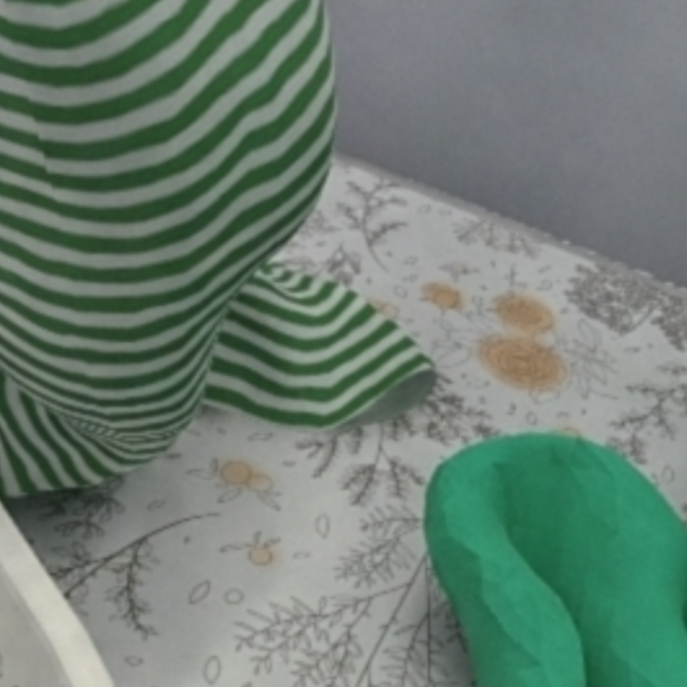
(1) What's the camera depth reading for pixel <582, 374> in inches? Just the number.
Solution: 22.9
(2) Does the camera see pixel <47, 276> from a shorter distance than pixel <486, 34>? Yes or no?
Solution: yes
(3) Along the viewing direction, how far away is pixel <273, 138> in inches? Just the number.
Solution: 12.7
(4) Which is the closer of the two, pixel <569, 79> or pixel <219, 683>?
Solution: pixel <219, 683>
(5) What's the range from the camera to pixel <574, 325> in inches? Just the number.
Solution: 24.2
